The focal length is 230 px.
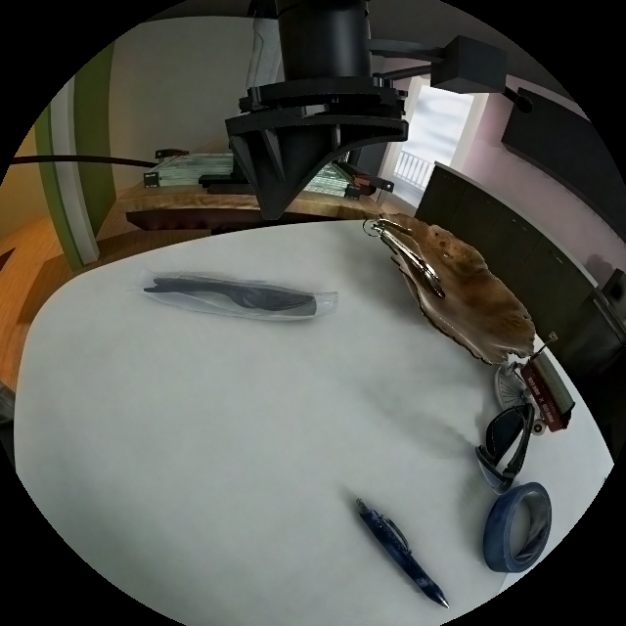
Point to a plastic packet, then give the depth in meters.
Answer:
(208, 292), 0.202 meters

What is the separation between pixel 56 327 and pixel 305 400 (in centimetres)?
28.7

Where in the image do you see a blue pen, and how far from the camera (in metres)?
(375, 518), 0.104 metres

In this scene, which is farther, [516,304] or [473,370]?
[516,304]

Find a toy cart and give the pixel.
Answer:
[551,416]

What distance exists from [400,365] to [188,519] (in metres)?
0.218

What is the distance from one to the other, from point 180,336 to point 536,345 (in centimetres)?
54.9

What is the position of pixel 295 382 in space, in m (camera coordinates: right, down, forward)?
(-0.014, 0.056, 0.179)

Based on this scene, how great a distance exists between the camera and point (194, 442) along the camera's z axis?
0.423ft

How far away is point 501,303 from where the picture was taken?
27.5 cm

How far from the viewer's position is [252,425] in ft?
0.486

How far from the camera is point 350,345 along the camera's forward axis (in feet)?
0.708

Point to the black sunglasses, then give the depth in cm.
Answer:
(499,426), 16.7 cm

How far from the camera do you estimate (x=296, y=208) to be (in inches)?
17.34

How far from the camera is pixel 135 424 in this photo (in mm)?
123

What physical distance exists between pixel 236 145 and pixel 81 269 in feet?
6.529

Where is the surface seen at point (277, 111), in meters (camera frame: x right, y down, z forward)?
(-0.018, -0.102, 0.085)

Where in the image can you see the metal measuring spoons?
(431, 282)

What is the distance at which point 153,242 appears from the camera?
1459 mm

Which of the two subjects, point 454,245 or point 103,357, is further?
point 454,245

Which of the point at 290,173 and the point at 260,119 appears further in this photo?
the point at 290,173

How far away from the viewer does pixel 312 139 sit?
109 millimetres
